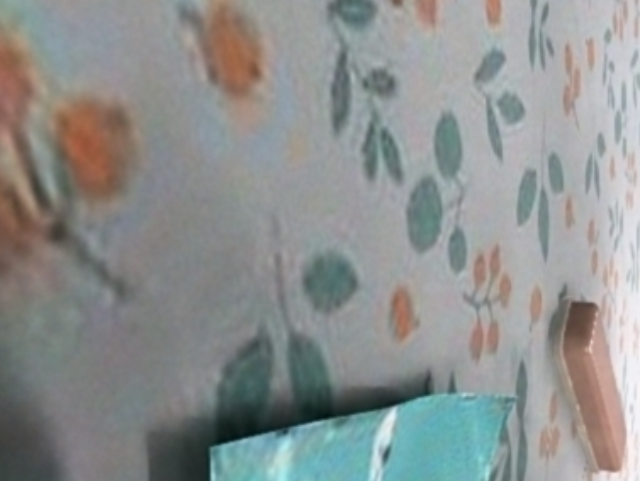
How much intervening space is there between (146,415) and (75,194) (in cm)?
5.2

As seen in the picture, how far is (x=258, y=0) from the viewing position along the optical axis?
201mm

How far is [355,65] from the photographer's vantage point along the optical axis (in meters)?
0.244

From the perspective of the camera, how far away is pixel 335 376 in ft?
0.770

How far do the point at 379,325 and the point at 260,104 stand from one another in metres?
0.097

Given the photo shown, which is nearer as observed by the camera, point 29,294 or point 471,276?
point 29,294

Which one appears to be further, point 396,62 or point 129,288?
point 396,62

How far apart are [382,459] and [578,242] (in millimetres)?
341

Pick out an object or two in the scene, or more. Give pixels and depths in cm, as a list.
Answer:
- pink bar (603, 439): 52.9 cm

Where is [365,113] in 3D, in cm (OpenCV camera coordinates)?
(1.7, -4.3, 25.0)

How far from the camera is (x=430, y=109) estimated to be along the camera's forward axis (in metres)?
0.295

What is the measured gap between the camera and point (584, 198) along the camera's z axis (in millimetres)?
537

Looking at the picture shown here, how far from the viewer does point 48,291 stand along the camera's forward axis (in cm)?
14.5

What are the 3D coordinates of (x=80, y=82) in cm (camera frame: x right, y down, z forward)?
(-4.7, -3.1, 15.2)

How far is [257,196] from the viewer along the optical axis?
0.200 m

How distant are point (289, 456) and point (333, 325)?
0.057 m

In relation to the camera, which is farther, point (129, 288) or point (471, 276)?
point (471, 276)

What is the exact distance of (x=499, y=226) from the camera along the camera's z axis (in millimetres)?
371
